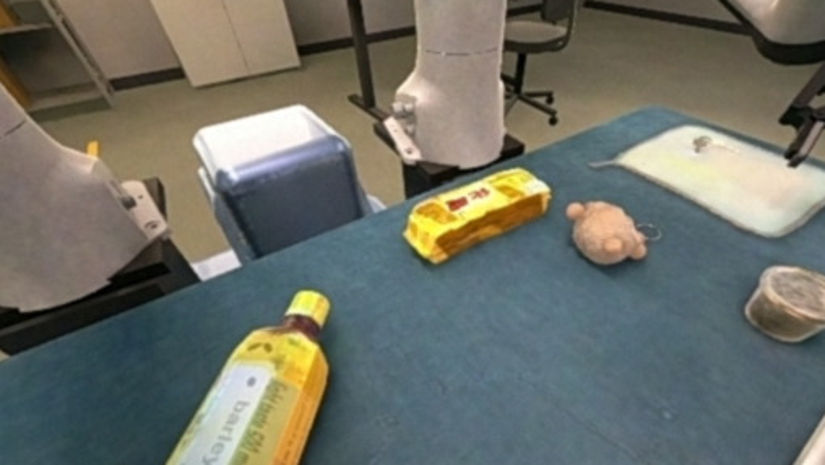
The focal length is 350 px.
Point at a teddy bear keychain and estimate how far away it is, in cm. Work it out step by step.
Location: (611, 238)
Opposite edges: (567, 212), (644, 255)
Span in pixels = sqrt((644 - 567)**2 + (255 - 212)**2) = 88 px
Physical span ~ 9.2 cm
Distance = focal length * physical span / span in pixels = 350 * 9.2 / 88 = 36.6 cm
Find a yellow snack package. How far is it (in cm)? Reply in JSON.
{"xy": [465, 225], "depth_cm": 36.9}
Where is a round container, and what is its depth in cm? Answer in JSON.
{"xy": [760, 312], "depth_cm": 30.7}
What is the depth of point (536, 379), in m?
0.286
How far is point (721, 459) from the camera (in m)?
0.243
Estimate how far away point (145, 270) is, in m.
0.366
